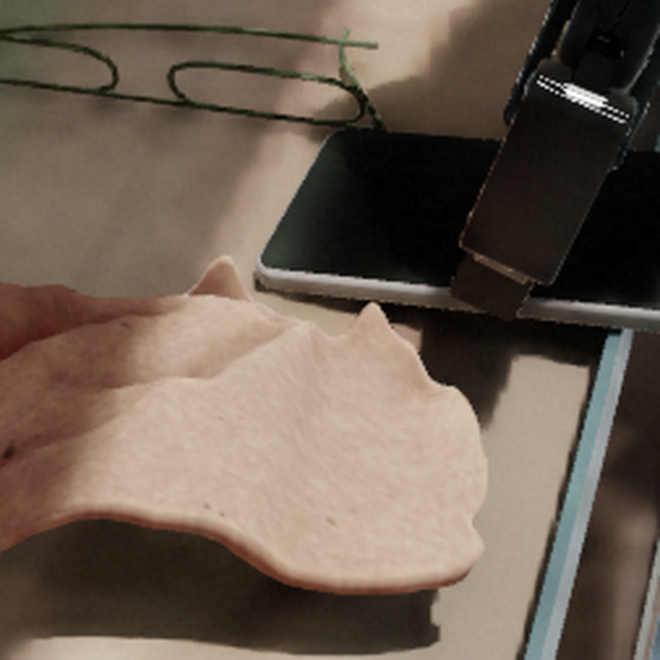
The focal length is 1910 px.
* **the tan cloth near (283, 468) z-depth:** 47.9 centimeters
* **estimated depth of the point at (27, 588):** 52.9 centimeters
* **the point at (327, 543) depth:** 48.3 centimeters
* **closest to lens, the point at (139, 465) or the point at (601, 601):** the point at (139, 465)
